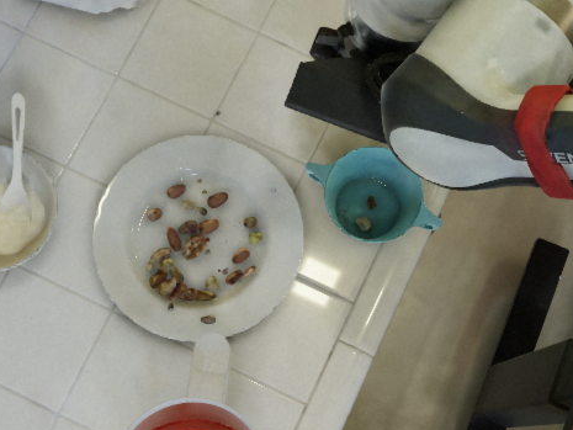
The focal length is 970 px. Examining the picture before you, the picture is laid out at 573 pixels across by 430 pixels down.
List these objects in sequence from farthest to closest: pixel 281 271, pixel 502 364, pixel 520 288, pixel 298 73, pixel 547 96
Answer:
pixel 520 288
pixel 502 364
pixel 281 271
pixel 298 73
pixel 547 96

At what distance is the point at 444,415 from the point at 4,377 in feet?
3.658

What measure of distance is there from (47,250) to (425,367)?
108.0 cm

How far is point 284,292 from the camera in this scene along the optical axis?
965 mm

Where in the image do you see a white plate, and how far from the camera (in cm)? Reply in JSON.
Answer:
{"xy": [239, 311], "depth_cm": 96.4}

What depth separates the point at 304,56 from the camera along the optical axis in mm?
1049

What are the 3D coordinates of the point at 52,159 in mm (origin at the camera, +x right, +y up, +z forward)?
(-242, 57, 1013)

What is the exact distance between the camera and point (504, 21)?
24.07 inches

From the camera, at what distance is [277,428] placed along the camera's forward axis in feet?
3.145

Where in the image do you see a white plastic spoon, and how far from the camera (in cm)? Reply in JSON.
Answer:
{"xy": [14, 191], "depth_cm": 97.4}

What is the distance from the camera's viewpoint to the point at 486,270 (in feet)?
6.402

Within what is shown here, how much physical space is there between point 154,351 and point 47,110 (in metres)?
0.278

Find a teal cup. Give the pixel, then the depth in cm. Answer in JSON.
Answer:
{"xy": [341, 194], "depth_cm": 100.9}

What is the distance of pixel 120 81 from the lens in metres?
1.035

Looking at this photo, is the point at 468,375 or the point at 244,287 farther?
the point at 468,375

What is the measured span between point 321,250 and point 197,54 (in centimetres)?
25.0

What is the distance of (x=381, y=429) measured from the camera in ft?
6.147

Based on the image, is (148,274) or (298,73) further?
(148,274)

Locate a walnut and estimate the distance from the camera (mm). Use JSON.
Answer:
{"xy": [187, 250], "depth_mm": 977}

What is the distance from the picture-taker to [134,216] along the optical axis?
0.991 m

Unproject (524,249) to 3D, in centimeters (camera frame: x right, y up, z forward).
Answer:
(48.2, -7.0, 196.4)
